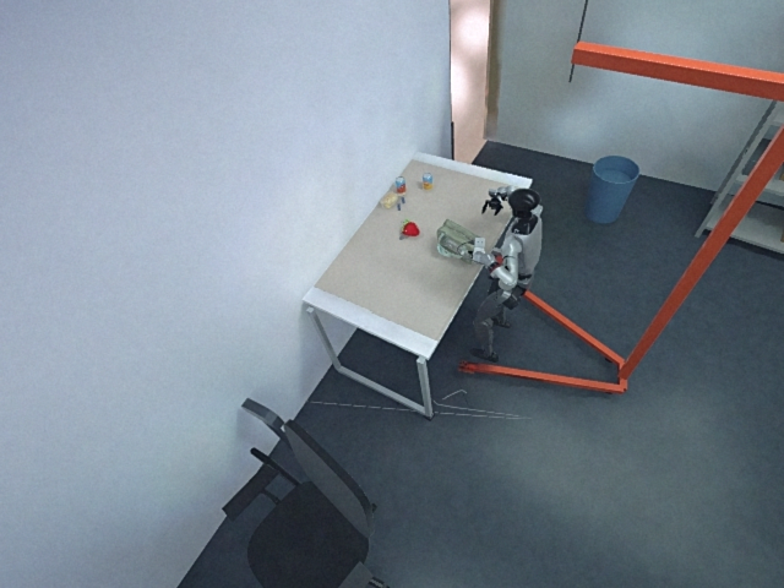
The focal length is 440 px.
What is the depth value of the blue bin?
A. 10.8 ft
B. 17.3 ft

A. 10.8 ft

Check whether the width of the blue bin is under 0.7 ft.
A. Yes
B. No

B. No

